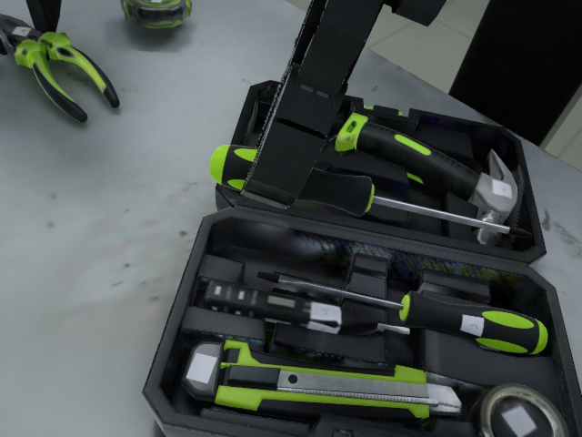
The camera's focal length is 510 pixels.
(1) What is the distance between the camera and the green handled pliers seen at (15, 29)? Round it.
Solution: 48 centimetres.
(2) Has pixel (543, 12) got more than 20 centimetres of space between it and the camera? Answer yes or no.
Solution: Yes.
(3) Which one is more distant from the lens: pixel (269, 390) or pixel (525, 93)?
Solution: Pixel (525, 93).
